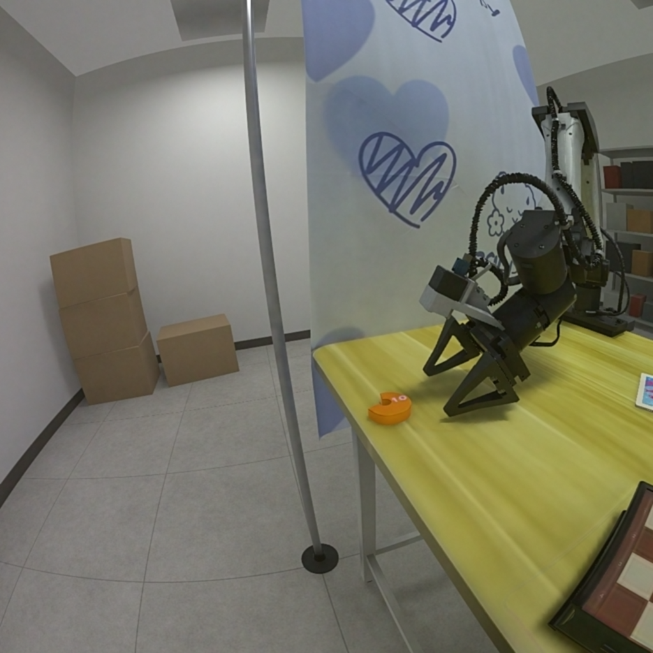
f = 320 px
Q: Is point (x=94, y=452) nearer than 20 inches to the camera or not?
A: No.
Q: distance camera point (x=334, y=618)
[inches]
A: 24.5
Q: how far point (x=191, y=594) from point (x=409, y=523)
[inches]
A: 29.9
